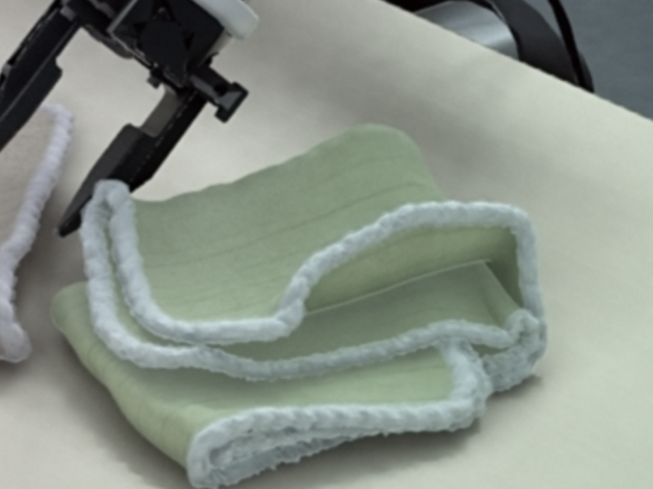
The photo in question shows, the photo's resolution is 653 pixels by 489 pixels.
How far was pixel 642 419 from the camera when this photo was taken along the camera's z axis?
4.180 feet

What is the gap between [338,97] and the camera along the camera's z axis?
1.50 m

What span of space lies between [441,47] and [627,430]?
1.061ft

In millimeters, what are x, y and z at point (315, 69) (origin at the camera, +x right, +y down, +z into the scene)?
(-5, -78, 1524)

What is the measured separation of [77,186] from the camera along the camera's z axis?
142.9 centimetres

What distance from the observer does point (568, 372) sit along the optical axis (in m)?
1.30

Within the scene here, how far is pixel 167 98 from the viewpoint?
1359 millimetres

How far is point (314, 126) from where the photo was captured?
4.843ft

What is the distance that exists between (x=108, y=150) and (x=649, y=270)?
220 millimetres

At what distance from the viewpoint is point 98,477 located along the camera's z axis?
1239mm

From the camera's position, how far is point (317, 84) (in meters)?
1.51

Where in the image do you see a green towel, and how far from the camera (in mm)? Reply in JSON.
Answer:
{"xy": [208, 316], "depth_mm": 1279}

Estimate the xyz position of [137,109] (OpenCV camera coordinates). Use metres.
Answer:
(-0.081, -0.058, 1.489)

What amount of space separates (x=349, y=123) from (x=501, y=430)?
0.25 meters
